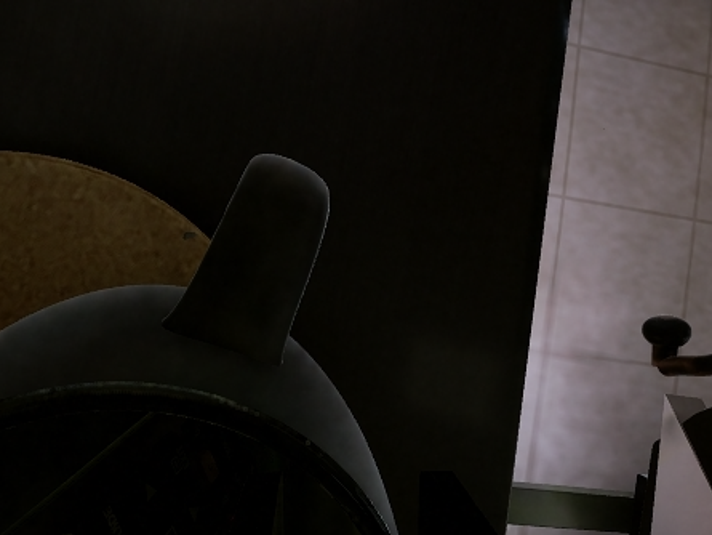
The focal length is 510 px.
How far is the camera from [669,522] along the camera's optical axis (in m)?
0.363

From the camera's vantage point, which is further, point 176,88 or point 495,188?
point 495,188

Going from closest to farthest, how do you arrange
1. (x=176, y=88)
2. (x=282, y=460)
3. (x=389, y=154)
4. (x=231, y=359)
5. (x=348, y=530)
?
(x=231, y=359)
(x=348, y=530)
(x=282, y=460)
(x=176, y=88)
(x=389, y=154)

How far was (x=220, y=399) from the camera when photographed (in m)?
0.067

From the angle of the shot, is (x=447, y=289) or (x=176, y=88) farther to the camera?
(x=447, y=289)

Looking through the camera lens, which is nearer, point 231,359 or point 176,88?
point 231,359

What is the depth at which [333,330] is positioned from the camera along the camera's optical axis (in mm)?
193

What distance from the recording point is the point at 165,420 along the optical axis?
0.109 m

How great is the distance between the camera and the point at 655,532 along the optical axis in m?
0.372

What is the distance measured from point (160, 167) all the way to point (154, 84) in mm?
29

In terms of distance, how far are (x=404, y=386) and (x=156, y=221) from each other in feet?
0.361

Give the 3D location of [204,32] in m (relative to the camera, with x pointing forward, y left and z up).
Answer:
(0.179, 0.055, 0.084)

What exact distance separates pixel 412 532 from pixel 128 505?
0.453 feet

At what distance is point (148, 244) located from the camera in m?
0.165

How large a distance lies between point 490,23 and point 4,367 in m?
0.206

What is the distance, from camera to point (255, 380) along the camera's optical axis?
0.077m

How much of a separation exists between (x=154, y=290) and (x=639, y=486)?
1.098 metres

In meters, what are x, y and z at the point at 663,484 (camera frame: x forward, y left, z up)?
(0.371, -0.206, -0.146)

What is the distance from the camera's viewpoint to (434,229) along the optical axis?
0.666 ft

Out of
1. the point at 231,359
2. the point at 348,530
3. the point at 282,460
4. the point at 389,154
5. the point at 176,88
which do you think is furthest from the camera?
the point at 389,154

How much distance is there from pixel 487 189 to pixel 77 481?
172 millimetres

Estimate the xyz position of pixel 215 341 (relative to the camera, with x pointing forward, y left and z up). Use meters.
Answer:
(0.082, 0.023, -0.012)

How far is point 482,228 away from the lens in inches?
8.20
